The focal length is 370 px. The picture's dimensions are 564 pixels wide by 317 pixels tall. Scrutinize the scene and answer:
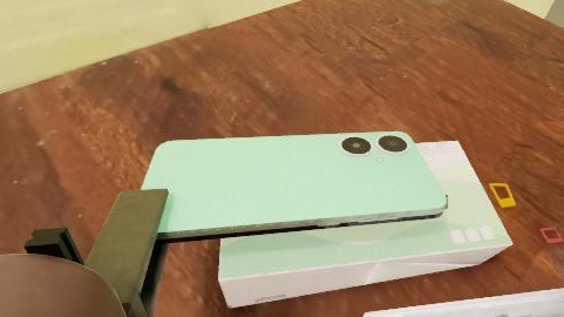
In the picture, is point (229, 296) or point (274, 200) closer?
point (274, 200)

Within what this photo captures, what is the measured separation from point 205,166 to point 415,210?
0.124m

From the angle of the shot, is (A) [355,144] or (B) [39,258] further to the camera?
(A) [355,144]

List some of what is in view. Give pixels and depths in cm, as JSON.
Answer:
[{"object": "mint green smartphone", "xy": [259, 197], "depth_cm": 20.6}]

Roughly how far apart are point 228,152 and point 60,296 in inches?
5.93

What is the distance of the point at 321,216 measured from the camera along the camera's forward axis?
0.193 m

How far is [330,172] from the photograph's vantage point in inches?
8.70

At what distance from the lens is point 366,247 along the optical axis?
0.228 m

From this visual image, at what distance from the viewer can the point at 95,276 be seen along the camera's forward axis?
10.3 centimetres

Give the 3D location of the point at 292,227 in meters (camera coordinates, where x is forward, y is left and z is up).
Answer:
(0.194, -0.007, -0.036)

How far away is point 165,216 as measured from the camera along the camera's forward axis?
0.198 meters

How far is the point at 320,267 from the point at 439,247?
78 millimetres

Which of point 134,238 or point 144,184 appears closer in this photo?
point 134,238

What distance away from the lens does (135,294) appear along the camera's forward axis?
133mm

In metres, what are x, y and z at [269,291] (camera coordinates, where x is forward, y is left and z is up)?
(0.248, 0.006, -0.086)

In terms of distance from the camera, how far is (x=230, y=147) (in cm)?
24.3

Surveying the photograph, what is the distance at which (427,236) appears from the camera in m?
0.231
